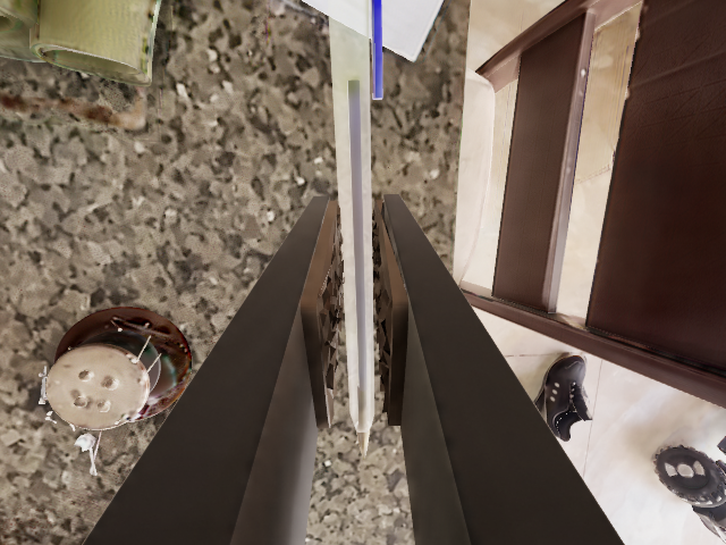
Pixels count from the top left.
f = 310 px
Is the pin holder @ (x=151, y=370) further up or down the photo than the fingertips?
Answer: Down.
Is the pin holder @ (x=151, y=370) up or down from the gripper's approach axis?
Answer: Down.
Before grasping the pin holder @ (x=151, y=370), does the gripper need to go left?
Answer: Yes.
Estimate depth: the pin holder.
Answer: 0.178 metres.
